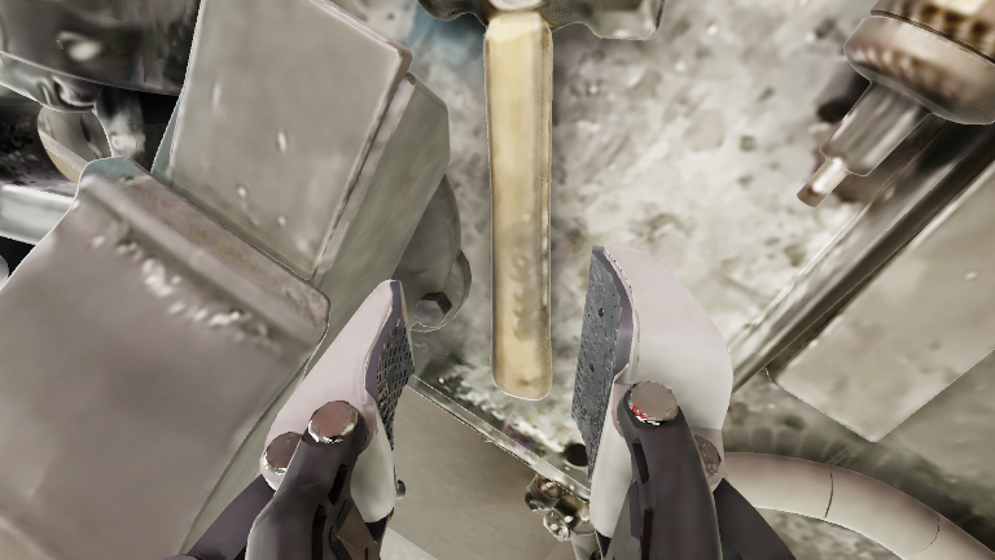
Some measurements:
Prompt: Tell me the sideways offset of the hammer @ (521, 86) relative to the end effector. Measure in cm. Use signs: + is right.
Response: 0.9

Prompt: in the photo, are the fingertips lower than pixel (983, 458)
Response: no

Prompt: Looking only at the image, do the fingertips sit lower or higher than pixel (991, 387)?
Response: higher

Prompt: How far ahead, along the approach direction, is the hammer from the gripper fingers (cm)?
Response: 8.5

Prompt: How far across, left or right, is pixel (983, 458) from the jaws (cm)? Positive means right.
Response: 20.6

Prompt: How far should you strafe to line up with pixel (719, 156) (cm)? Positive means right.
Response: 8.6

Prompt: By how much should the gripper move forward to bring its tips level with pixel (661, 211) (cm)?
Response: 7.2

